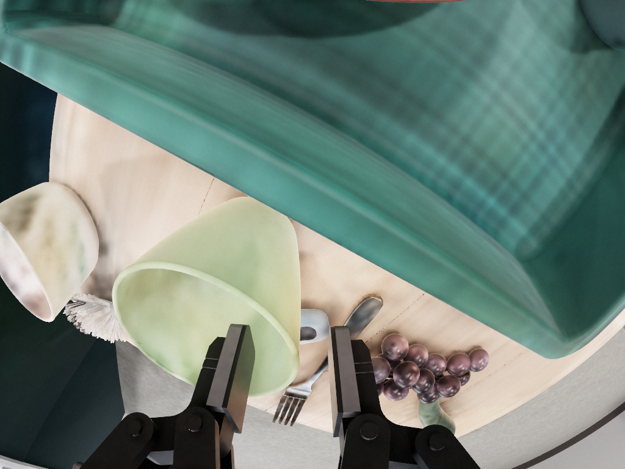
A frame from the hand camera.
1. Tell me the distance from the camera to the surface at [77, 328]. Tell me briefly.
Approximately 208 mm.
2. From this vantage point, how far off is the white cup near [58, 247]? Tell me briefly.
Depth: 133 mm.
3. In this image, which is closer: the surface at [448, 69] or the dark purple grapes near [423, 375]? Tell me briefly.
The surface at [448, 69] is nearer.
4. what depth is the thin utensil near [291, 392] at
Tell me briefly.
The depth is 254 mm.
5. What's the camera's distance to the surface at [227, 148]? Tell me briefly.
It's roughly 64 mm from the lens.
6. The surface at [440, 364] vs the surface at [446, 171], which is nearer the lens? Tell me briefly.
The surface at [446, 171], it seems.
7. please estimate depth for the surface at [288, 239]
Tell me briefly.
The depth is 130 mm.
